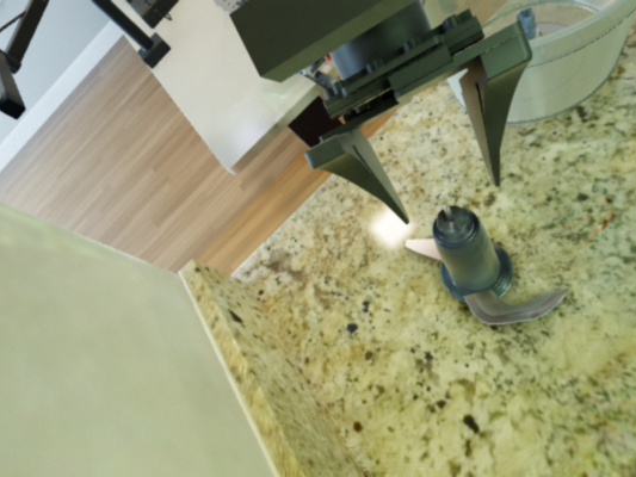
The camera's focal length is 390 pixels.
**Question:** Range to the food processor blade @ <465, 253>?
**Answer:** The food processor blade @ <465, 253> sits about 11.5 in away.

**Question:** Can you tell how far point <29, 13> is from the camera?
**Answer:** 27.4 in, roughly.

**Question:** If I'm looking through this camera, how far away is point <192, 106>?
**Answer:** Around 31.9 in.

